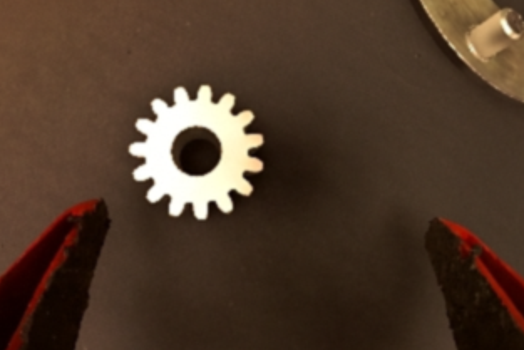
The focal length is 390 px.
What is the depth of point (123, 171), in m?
0.140
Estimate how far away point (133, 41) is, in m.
0.148
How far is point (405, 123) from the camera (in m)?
0.147
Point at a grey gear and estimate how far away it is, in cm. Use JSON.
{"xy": [230, 146], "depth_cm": 11.8}
